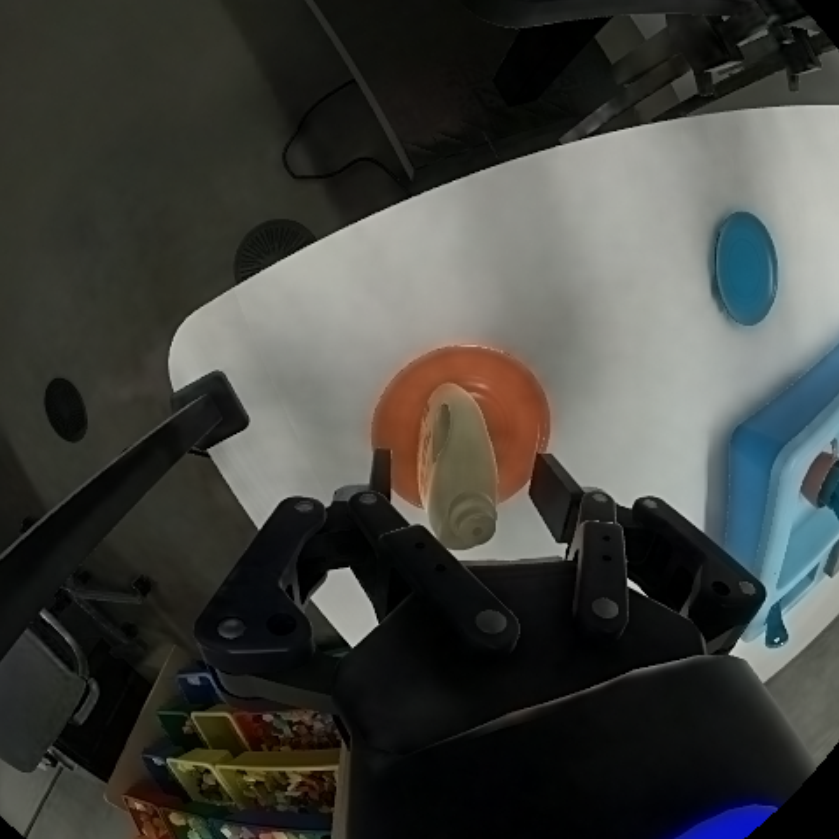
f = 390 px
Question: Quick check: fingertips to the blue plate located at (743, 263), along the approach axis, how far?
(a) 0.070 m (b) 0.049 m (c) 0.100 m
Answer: c

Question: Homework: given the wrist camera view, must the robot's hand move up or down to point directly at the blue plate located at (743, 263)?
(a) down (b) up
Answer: b

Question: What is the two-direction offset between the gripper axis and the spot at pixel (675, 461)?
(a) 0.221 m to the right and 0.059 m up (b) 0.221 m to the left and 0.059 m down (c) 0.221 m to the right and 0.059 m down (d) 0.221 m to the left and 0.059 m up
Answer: c

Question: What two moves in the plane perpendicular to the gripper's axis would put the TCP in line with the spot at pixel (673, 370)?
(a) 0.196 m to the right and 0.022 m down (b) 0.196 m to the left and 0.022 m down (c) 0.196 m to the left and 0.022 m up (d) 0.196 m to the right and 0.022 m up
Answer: d

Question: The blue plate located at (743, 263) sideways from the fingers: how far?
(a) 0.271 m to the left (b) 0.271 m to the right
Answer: b

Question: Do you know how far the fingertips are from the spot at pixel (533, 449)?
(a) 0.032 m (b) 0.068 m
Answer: b

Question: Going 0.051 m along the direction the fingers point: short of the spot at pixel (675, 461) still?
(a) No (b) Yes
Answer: b

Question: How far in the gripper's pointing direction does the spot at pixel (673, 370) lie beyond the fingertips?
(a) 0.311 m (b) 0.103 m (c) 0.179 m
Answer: b

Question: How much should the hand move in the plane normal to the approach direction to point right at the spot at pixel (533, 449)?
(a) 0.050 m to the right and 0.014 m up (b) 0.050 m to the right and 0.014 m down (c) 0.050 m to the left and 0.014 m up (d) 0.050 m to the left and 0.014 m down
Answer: b

